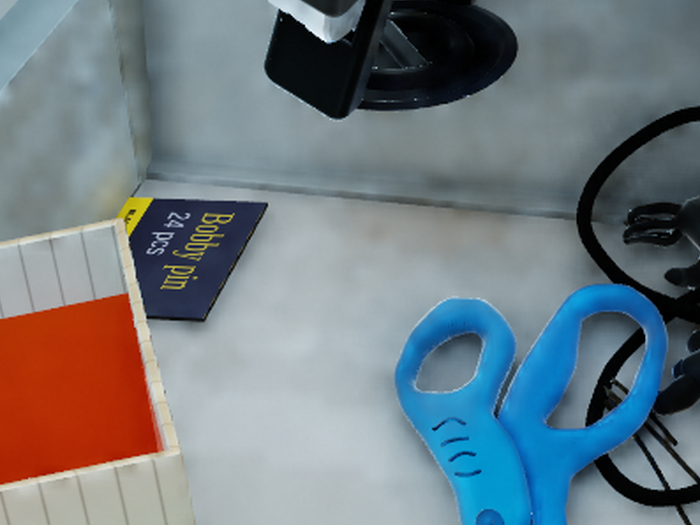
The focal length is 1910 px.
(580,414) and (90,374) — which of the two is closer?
(90,374)

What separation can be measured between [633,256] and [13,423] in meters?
0.180

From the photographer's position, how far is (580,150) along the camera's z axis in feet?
1.610

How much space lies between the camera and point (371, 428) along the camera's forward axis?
43.2 centimetres

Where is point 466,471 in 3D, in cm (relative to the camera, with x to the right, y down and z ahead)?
(2.5, 4.4, 40.6)

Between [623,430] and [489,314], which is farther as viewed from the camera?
[489,314]

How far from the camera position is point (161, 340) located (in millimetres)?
465

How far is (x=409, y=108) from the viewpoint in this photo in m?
0.396

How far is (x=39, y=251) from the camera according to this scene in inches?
13.58

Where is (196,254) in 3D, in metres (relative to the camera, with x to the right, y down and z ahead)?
(-0.039, -0.002, 0.489)

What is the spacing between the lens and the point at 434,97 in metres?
0.398

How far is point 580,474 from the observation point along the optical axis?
16.29 inches

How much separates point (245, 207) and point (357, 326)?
60 mm

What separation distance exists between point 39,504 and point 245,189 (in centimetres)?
23.5

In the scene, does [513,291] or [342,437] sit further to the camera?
[513,291]

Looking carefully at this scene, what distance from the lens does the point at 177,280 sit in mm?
480
